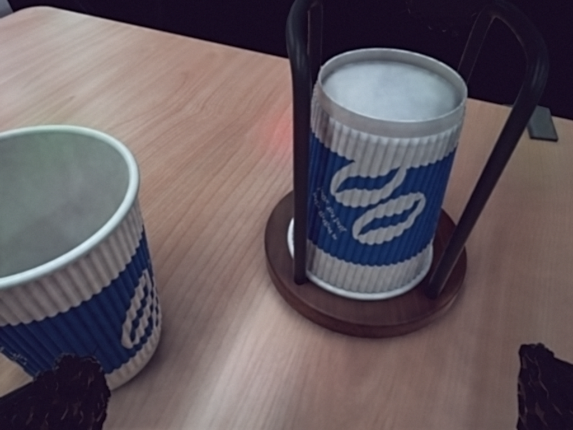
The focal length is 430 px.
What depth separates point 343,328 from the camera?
0.200 meters

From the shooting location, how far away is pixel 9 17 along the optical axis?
1.525ft

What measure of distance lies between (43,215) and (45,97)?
21.6cm

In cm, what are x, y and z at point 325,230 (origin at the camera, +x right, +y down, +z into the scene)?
(1.7, 0.7, 18.8)

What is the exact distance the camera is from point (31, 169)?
6.65 inches

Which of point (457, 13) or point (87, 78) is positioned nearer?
point (457, 13)

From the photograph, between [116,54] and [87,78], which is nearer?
[87,78]

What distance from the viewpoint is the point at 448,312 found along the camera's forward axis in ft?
0.705

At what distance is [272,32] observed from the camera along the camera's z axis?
1287mm

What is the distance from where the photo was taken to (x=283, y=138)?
0.316 m

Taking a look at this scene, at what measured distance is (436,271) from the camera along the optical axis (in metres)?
0.193

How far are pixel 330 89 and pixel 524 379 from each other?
0.119m

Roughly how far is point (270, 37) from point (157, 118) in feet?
3.512

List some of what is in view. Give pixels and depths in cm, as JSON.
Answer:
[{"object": "brown round cup holder", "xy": [448, 261], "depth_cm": 18.4}]

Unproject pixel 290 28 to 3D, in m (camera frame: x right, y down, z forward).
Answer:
(0.001, -0.062, 0.143)

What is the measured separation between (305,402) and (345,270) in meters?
0.059

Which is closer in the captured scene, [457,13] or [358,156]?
[457,13]

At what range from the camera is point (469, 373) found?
193 millimetres
